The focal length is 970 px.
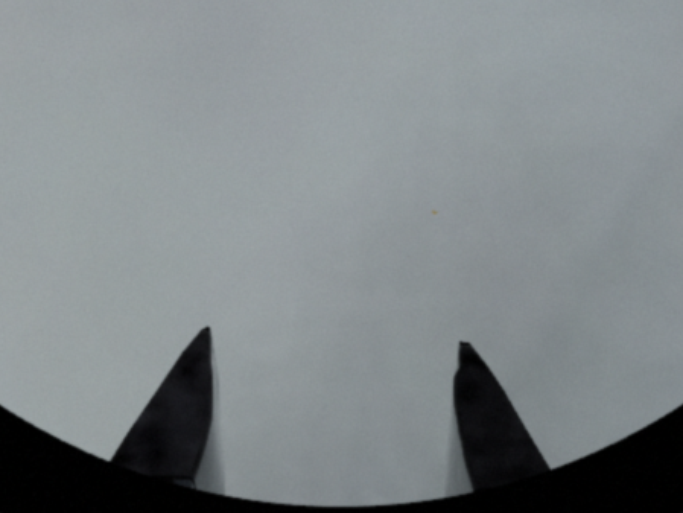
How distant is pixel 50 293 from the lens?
317 millimetres

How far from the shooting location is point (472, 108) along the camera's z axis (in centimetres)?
32.7

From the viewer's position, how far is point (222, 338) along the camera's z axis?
0.32 metres

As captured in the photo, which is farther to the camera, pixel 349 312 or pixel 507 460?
pixel 349 312

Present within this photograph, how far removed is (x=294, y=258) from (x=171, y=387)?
0.20 m

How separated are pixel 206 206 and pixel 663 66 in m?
0.16

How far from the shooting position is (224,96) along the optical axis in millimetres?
327

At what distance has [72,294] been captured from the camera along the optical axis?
0.32 metres

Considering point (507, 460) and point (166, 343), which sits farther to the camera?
point (166, 343)

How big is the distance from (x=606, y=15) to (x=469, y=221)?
0.09 metres

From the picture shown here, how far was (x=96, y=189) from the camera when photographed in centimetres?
32.2

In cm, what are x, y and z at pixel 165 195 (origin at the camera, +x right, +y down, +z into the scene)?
(-5.8, -2.0, 32.2)

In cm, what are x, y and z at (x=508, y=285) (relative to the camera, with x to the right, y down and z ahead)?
(5.5, 0.9, 31.8)

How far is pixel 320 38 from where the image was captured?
33.0cm

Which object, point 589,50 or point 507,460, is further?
point 589,50

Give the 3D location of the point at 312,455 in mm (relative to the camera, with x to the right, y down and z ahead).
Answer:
(-9, 63, 309)

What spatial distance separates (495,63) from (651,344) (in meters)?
0.11

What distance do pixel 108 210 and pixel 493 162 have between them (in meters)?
0.13

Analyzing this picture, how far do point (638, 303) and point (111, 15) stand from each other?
200mm

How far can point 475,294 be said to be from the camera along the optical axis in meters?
0.32

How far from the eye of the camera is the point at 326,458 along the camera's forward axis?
0.31 metres
